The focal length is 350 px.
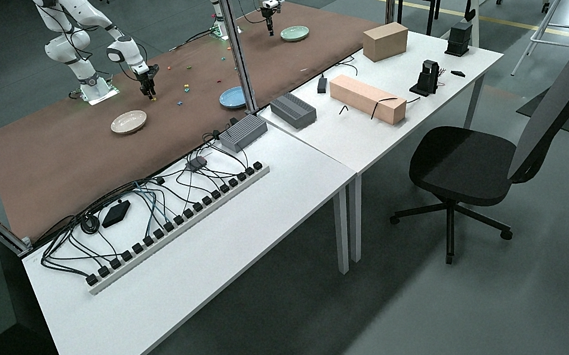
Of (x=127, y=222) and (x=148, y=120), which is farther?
(x=148, y=120)

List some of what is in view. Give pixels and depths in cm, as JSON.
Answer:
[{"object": "cardboard box", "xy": [390, 34], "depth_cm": 196.5}, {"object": "dark grey power supply", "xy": [289, 112], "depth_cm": 170.9}, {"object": "green plate", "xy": [297, 35], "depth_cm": 244.5}, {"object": "black stand", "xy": [459, 34], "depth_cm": 188.4}, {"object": "black power adapter", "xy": [113, 219], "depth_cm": 142.7}]

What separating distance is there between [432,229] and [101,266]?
5.664 feet

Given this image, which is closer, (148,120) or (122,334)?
(122,334)

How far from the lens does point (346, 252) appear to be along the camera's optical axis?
1.805m

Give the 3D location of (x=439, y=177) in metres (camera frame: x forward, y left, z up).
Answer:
(1.698, -0.752, 0.001)

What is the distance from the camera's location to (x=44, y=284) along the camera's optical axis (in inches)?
50.40

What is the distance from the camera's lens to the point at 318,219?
223.1cm

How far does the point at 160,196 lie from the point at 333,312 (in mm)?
1041

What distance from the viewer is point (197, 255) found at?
127.0 cm

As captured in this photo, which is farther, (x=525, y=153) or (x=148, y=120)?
(x=148, y=120)

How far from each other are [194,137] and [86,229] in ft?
2.137

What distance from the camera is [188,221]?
53.29 inches

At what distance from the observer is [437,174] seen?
67.29 inches

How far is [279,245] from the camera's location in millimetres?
2135

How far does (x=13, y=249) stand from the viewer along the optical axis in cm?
136.6

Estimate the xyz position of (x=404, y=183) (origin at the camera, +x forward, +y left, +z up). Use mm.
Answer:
(2332, -805, -39)

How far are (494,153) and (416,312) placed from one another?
35.12 inches
